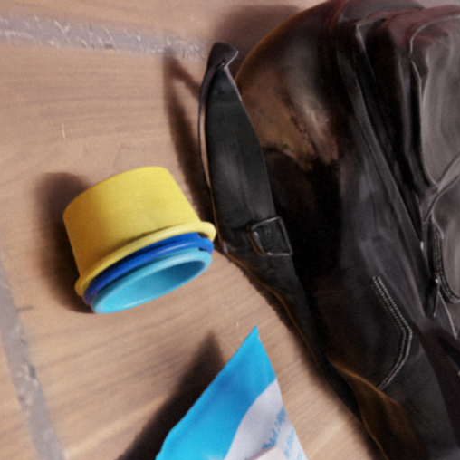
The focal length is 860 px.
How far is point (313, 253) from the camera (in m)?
0.688
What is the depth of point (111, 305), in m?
0.512
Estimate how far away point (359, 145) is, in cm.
65.4
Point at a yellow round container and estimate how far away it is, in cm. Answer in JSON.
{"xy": [98, 237], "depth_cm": 46.8}
